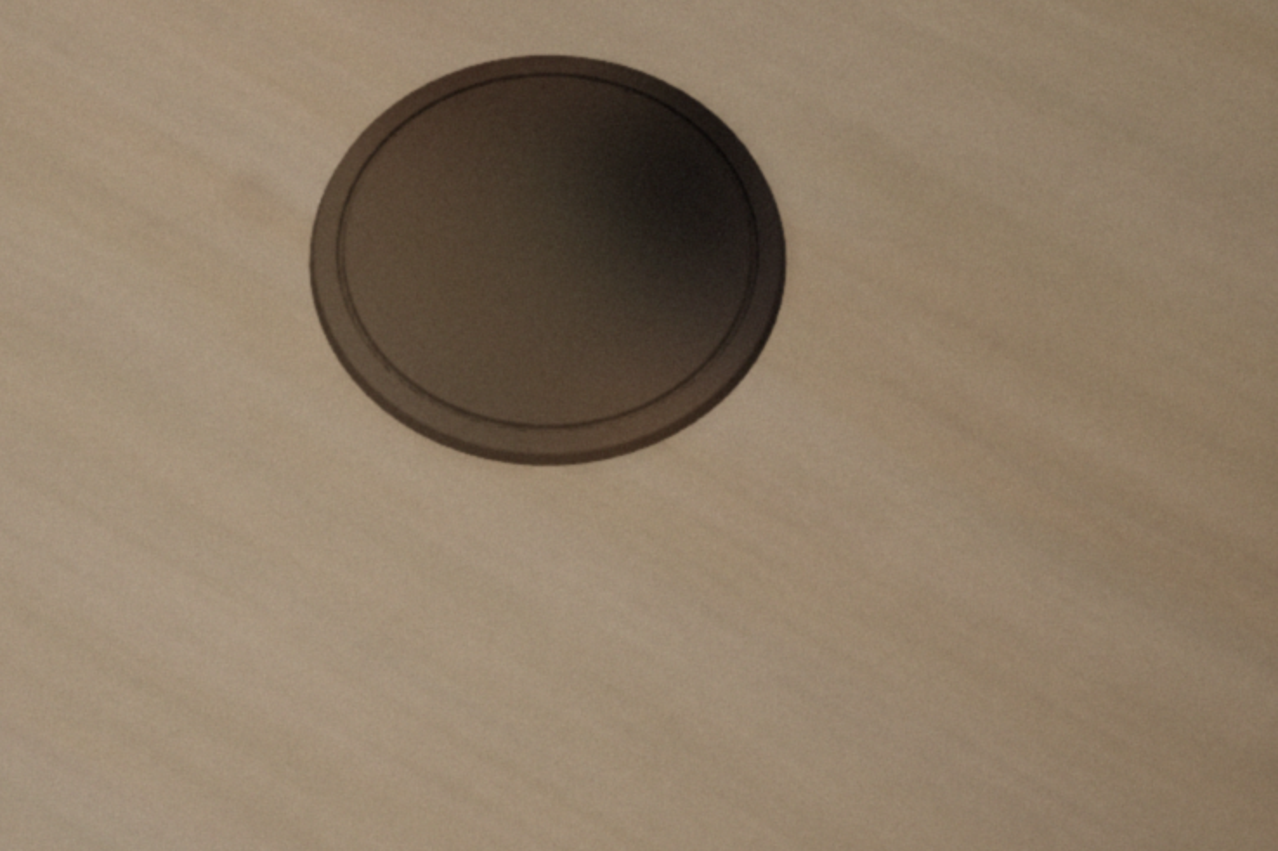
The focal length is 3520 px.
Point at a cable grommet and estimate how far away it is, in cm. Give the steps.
Location: (531, 198)
Edges: (309, 260), (785, 260)
Apparent size = 785 − 309 = 476 px
True size ≈ 4.8 cm
Distance = focal length × true size / apparent size = 3520 × 4.8 / 476 = 35.5 cm
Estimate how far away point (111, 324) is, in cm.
35.8
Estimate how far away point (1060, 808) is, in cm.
32.6
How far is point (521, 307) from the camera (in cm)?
35.4
